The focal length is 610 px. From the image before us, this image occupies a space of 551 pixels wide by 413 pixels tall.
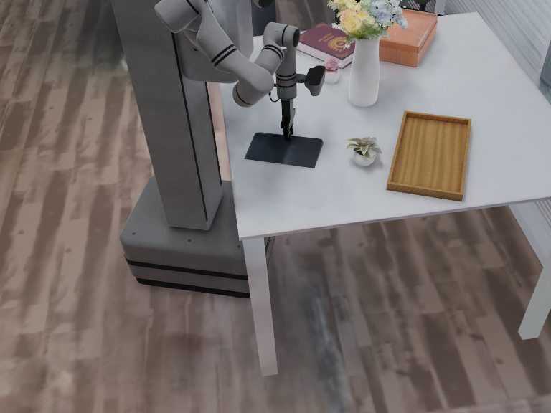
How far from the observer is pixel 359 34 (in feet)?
5.72

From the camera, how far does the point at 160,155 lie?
2005mm

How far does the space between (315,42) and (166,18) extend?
843mm

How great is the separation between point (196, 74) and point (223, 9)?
23.3 cm

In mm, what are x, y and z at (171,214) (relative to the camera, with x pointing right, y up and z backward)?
(-372, -27, -2198)

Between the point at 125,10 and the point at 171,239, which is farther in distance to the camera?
the point at 171,239

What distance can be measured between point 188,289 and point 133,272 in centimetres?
21.9

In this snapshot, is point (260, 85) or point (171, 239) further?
point (171, 239)

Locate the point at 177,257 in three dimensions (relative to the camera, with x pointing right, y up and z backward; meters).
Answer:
(-0.356, -0.187, -2.229)

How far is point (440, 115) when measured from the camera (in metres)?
1.85

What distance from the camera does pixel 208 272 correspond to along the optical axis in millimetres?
2251

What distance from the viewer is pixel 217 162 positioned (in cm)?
225.9

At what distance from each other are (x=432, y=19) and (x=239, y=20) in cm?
84.0

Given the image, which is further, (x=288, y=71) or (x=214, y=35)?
(x=288, y=71)

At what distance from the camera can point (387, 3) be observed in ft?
5.74

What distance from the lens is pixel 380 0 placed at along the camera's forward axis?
5.742 ft

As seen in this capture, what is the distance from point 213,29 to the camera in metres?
1.45
